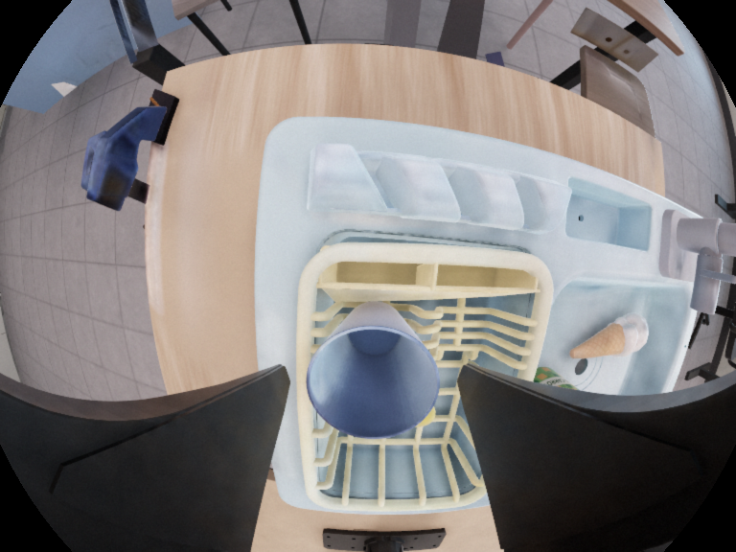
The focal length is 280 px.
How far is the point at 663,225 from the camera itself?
0.121 metres

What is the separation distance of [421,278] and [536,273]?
0.202 feet

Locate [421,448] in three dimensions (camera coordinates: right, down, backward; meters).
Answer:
(0.046, 0.151, -0.208)

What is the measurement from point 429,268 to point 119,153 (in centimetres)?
24.5

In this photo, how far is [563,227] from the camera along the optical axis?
0.414 ft

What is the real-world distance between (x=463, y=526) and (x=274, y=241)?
1.697 feet

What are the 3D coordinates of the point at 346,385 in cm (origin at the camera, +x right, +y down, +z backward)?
(-1.0, 5.3, -12.7)

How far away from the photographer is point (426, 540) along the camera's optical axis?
1.001 ft

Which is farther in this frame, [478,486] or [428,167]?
[478,486]

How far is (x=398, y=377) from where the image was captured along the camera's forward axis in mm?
134

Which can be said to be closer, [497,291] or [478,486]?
[497,291]

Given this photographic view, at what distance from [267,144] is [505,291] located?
0.451 feet

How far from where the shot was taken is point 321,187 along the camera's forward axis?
108 mm

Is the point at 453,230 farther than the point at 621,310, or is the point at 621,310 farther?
the point at 621,310

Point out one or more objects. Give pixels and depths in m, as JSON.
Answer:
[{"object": "blue clamp", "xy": [111, 186], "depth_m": 0.146}, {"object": "ice cream cone", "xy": [608, 340], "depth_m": 0.170}, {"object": "yellow dish rack", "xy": [352, 287], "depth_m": 0.126}, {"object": "blue cup", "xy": [366, 349], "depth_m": 0.164}]

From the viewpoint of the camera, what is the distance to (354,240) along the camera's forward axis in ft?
0.595

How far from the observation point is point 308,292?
0.123 metres

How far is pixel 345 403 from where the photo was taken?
0.115 metres
